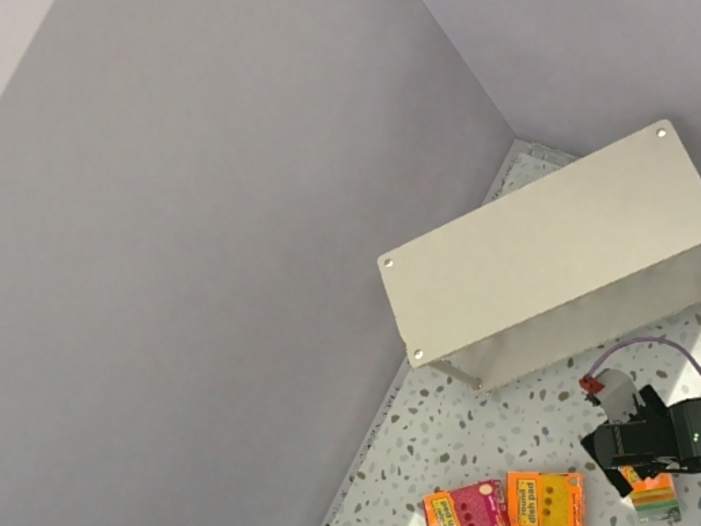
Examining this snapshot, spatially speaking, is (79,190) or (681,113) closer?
(79,190)

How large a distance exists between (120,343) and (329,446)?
0.657 metres

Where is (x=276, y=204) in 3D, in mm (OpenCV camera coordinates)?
(-108, -86, 1275)

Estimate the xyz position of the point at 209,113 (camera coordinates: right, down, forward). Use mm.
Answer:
(-178, -189, 1100)

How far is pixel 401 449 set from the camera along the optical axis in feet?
5.568

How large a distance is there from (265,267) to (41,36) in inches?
20.72

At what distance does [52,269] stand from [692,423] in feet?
2.588

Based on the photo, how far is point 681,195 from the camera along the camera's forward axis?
4.058 ft

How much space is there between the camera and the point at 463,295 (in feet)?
4.415

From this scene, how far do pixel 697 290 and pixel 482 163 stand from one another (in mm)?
492

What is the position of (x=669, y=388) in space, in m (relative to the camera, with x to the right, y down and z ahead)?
(0.552, 0.217, 1.506)

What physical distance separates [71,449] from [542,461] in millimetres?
836

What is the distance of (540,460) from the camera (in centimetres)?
157.2

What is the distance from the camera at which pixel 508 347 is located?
1586mm

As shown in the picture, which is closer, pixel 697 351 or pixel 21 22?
pixel 21 22

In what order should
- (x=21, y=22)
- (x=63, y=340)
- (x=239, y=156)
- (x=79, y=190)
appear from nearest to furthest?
1. (x=21, y=22)
2. (x=79, y=190)
3. (x=63, y=340)
4. (x=239, y=156)

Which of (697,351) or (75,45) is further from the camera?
(697,351)

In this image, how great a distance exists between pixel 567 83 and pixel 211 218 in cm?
62.8

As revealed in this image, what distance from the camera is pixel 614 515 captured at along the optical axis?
1.490 meters

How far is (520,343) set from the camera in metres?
1.578

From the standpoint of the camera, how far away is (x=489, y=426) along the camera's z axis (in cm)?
163.1

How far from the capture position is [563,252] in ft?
4.242

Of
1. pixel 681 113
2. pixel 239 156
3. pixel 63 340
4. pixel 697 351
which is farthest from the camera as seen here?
pixel 697 351
